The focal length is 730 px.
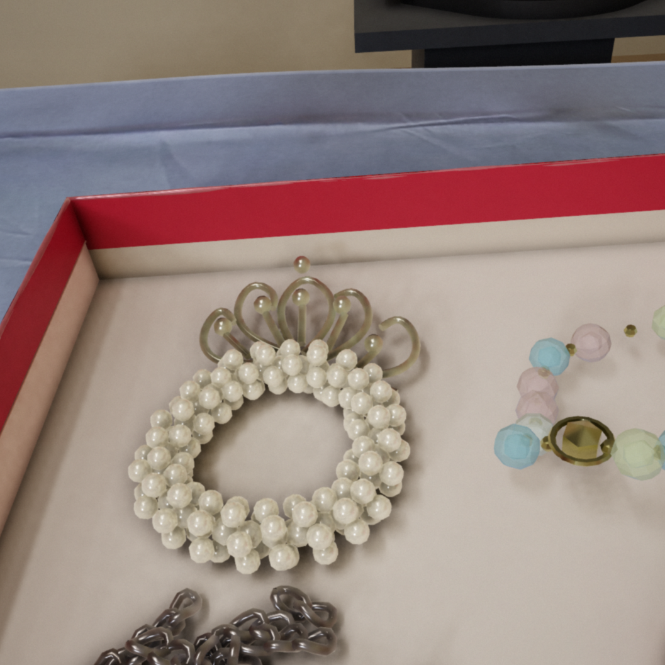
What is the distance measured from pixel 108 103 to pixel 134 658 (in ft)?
0.851

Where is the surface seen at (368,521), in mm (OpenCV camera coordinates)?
(7, 36, 141)

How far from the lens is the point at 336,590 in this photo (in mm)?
135

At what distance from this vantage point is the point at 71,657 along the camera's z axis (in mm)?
129

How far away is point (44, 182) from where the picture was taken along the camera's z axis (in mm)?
264

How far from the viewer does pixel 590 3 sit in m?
0.450

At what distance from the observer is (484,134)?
271 mm

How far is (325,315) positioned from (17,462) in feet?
0.275

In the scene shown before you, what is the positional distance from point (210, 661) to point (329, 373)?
0.064 meters

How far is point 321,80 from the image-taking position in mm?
329

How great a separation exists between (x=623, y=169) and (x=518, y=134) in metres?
0.077

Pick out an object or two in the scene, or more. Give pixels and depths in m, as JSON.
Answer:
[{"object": "chain necklace", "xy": [207, 651], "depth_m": 0.120}, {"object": "pastel bead bracelet", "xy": [536, 423], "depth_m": 0.147}, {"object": "white pearl bracelet", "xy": [173, 484], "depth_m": 0.142}]

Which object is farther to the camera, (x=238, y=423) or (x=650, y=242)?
(x=650, y=242)

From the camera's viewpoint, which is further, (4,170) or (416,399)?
(4,170)

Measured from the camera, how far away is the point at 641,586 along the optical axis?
0.434 feet

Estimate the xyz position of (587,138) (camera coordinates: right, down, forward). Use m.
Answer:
(0.091, -0.070, 0.264)

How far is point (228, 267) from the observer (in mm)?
216

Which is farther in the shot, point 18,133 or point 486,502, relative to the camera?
point 18,133
